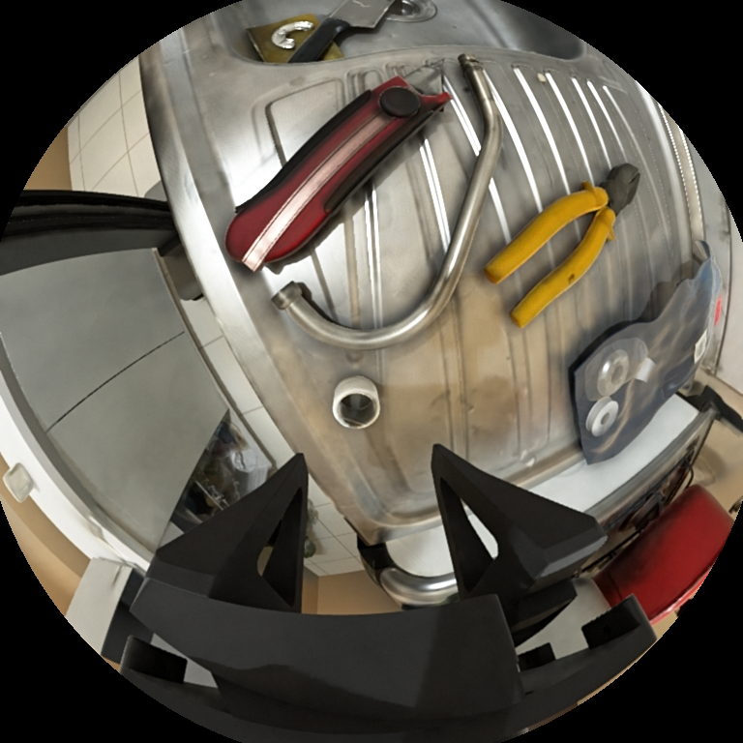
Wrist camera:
Query: 1.7 cm wide hole, the small white ring at x=368, y=417 pass or not
(Y/N)
Result: N
Query: Checking: how far is the yellow handled pliers at x=613, y=188 from the curved metal spout pipe at x=449, y=275? Use centimeters.
Result: ~17.4 cm
Query: How far are the stove grate at x=599, y=560 and the small white ring at x=368, y=417 from each other? Use centimeters.
Result: ~49.8 cm
Query: What's the depth of the stove grate at x=599, y=560 in this frame? Use centimeters.
Result: ~26.3 cm
